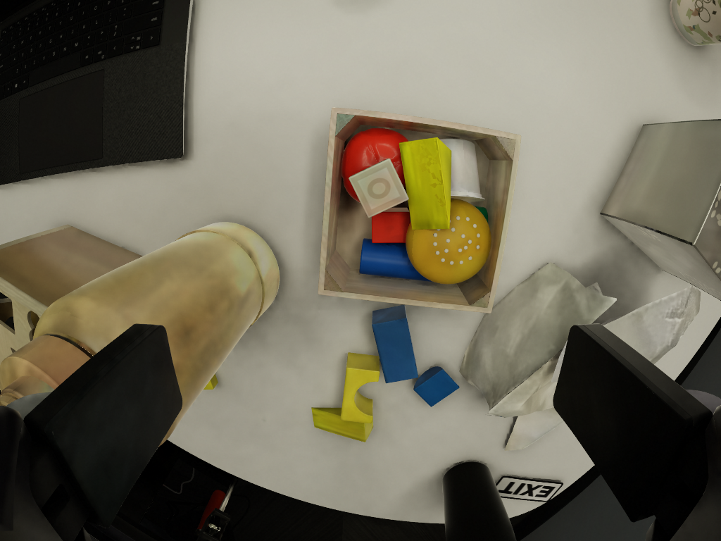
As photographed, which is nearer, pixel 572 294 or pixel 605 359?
pixel 605 359

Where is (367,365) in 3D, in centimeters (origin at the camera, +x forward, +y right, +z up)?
(32.6, 0.7, -8.5)

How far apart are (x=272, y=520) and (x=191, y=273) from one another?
1.77 metres

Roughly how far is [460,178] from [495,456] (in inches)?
12.69

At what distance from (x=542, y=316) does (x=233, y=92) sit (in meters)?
0.33

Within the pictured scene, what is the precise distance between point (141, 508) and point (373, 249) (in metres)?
0.47

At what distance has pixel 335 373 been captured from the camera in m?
0.35

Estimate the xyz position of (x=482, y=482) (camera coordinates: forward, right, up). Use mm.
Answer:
(341, 132, -229)

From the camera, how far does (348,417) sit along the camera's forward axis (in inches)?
13.14

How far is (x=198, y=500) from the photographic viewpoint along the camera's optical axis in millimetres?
1465

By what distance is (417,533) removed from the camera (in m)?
1.44

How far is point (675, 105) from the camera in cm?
25.7

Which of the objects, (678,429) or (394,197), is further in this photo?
(394,197)

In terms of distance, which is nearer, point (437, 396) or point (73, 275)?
point (73, 275)

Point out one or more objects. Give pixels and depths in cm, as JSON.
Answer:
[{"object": "toy bun", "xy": [443, 257], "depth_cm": 26.0}, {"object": "yellow wedge", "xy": [427, 177], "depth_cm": 24.2}, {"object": "exit sticker", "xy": [534, 492], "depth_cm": 39.2}, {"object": "crumpled white sheet", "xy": [535, 308], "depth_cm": 29.5}, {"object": "blue block", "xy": [391, 330], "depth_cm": 30.5}, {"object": "yellow block", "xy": [364, 368], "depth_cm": 32.0}]

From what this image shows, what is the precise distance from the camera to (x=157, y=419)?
62 millimetres

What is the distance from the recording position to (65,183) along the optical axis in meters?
0.31

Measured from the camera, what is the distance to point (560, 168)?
288mm
